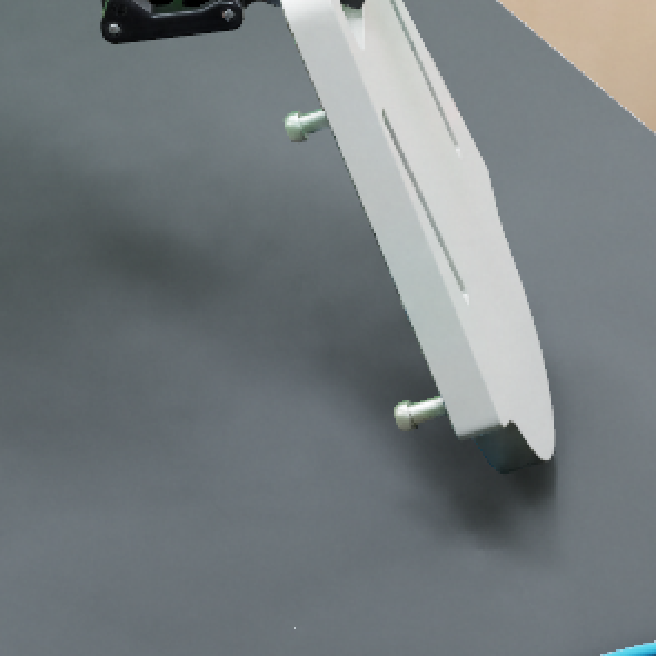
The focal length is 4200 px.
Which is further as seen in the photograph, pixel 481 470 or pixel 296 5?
pixel 481 470

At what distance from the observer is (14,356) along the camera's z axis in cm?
184.4

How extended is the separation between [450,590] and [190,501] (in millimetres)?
117

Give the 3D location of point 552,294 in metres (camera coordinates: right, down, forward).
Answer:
(0.105, -0.016, 1.955)

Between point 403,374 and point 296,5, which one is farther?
point 403,374

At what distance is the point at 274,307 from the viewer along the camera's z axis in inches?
75.09

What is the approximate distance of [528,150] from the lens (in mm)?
2048

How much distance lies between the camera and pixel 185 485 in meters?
1.794

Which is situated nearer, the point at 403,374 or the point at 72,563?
the point at 72,563

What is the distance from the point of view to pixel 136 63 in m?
2.046

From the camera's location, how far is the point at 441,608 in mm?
1760

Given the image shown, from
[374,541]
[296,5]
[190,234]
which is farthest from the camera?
[190,234]

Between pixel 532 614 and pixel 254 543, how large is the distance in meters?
0.121

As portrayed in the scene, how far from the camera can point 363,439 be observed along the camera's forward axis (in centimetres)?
184.2

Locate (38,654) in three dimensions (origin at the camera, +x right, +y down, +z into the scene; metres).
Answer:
(-0.116, 0.132, 1.692)

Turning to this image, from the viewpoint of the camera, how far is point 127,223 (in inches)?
76.34

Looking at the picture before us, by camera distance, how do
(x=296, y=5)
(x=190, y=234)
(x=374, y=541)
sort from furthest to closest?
(x=190, y=234)
(x=374, y=541)
(x=296, y=5)

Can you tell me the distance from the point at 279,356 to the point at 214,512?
0.389 feet

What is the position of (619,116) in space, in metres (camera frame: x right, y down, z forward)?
(0.145, -0.105, 2.086)

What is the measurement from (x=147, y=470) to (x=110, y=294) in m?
0.123

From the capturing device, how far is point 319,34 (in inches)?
65.57

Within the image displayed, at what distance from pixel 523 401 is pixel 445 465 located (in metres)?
0.056

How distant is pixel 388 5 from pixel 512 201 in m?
0.255
